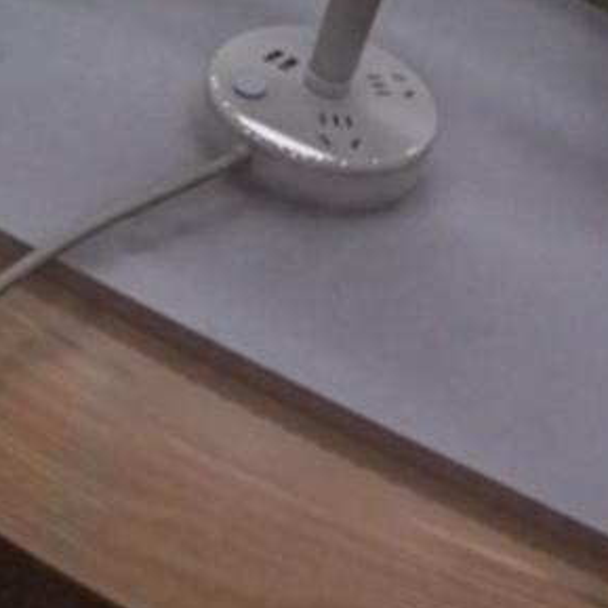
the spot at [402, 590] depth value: 0.224 meters
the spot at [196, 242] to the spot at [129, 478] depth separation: 0.043 meters
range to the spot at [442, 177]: 0.329 meters
